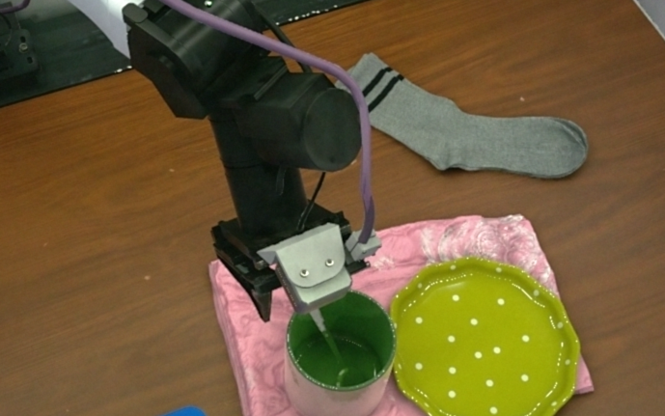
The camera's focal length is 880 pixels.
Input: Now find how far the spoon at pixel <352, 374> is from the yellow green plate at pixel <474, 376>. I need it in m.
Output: 0.128
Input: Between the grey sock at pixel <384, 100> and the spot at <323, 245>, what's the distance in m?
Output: 0.507
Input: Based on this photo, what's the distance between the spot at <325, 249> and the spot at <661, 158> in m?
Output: 0.615
